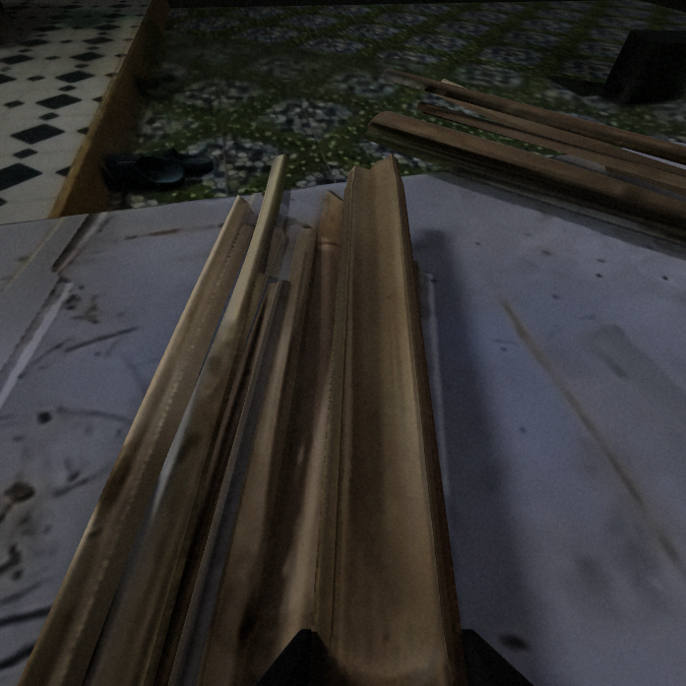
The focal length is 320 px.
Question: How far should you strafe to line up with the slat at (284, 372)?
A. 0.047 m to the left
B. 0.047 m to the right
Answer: A.

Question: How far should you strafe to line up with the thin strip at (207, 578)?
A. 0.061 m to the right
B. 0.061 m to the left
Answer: B.

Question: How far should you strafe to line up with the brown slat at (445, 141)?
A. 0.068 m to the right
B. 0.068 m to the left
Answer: A.

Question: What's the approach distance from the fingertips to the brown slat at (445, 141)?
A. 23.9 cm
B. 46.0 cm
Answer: A.

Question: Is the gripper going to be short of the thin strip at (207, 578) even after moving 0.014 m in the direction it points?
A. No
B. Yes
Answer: B.

